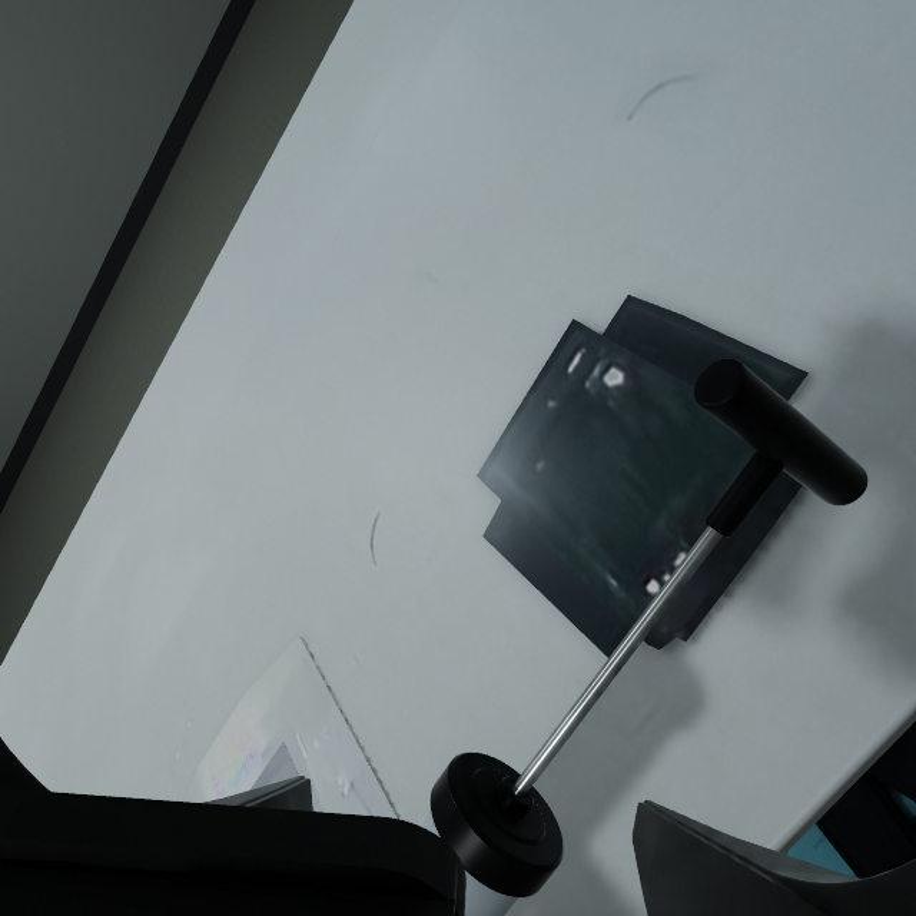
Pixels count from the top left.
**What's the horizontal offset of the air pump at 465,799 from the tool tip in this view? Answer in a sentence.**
Seen from the wrist camera, the air pump at 465,799 is offset from the fingertips by 0.3 centimeters left.

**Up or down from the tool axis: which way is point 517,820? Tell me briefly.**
It's down in the gripper's frame.

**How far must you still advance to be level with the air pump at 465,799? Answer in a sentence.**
The axial distance from the jaws to the air pump at 465,799 is 3.5 centimeters.

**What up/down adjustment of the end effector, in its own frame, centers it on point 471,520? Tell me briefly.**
You'd move 5.2 centimeters down.

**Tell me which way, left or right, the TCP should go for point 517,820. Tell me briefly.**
Point 517,820 lies to the gripper's right.

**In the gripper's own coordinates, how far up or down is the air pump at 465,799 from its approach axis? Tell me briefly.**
Go 4.0 centimeters down.

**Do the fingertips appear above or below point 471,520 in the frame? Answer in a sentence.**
The fingertips appear below point 471,520 in the frame.

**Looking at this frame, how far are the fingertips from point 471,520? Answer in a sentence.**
Measured at the fingertips, my distance to point 471,520 is 23.7 centimeters.

